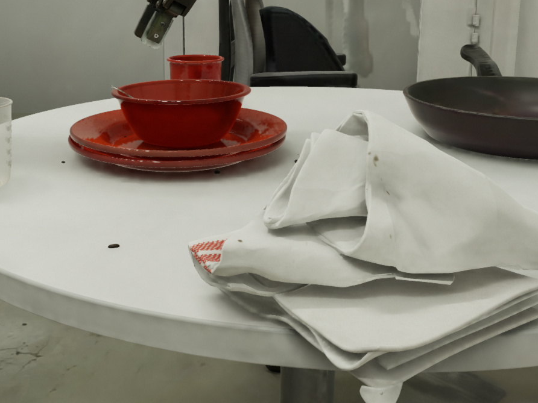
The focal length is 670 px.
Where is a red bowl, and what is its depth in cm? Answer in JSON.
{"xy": [213, 107], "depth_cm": 74.5}
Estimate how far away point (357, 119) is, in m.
0.450
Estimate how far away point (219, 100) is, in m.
0.738
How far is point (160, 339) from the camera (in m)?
0.429
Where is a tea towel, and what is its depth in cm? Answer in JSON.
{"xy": [319, 225], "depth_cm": 41.9}
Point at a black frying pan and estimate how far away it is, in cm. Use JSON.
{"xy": [465, 104], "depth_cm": 100.3}
